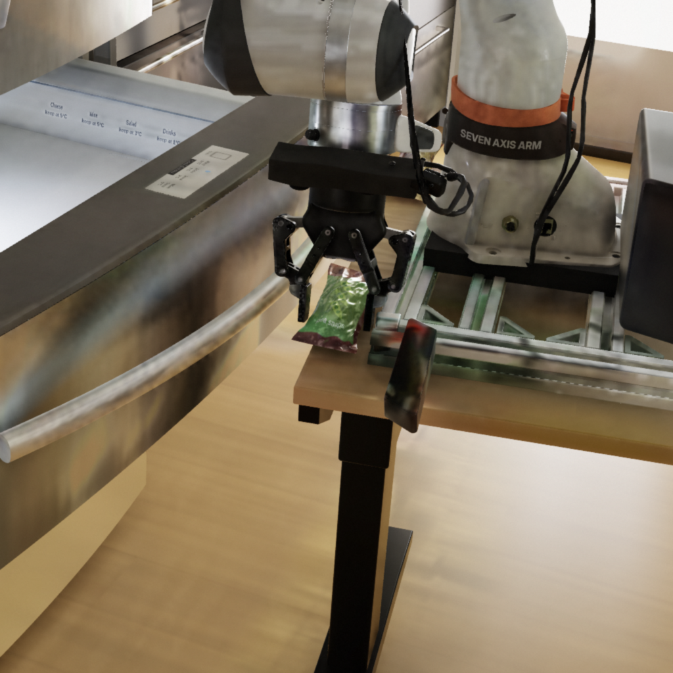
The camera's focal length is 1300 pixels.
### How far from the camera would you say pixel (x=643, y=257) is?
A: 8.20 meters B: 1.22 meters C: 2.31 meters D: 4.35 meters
B

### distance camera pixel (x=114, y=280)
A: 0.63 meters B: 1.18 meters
B

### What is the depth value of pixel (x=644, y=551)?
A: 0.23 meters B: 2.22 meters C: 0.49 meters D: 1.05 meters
B

